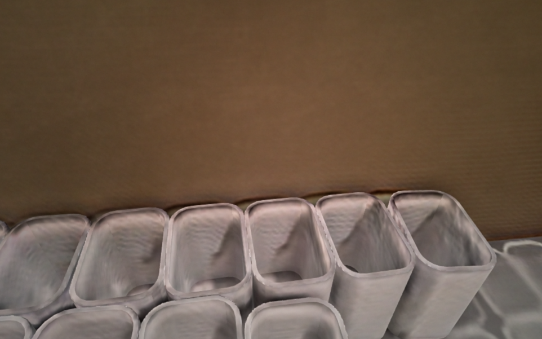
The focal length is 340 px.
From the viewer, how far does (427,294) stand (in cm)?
12.8

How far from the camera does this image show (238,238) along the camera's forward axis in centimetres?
15.1

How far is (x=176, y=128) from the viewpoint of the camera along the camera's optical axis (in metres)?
0.13

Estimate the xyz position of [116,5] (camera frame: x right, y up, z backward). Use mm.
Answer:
(-47, 49, -103)

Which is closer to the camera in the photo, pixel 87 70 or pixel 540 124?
pixel 87 70

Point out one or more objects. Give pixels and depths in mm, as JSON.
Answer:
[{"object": "open rounded rectangular casing", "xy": [376, 264], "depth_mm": 155}]

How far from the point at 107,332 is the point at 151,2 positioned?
10.7cm

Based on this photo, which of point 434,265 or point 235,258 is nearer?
point 434,265

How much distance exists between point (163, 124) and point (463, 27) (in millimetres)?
115

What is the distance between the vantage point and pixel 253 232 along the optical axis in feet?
0.50

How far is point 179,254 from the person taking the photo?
5.70 inches

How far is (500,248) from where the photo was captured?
194 mm

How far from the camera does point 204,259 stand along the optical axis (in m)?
0.16

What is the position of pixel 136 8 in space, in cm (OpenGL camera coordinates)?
(-4.1, 4.9, -10.4)

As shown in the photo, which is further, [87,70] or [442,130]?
[442,130]

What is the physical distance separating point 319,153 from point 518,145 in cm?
9.6

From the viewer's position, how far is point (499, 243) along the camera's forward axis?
0.20 meters

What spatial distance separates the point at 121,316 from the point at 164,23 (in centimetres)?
9.3
